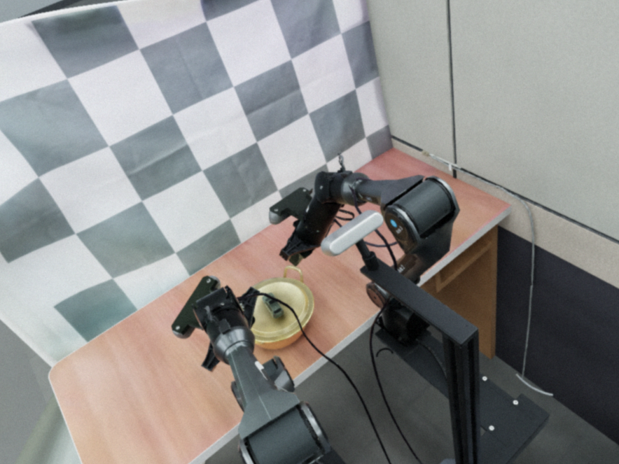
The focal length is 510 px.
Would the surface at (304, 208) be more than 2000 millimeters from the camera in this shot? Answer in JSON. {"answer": false}
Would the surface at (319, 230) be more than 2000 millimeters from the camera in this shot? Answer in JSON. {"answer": false}
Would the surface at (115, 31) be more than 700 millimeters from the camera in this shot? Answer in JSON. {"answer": true}
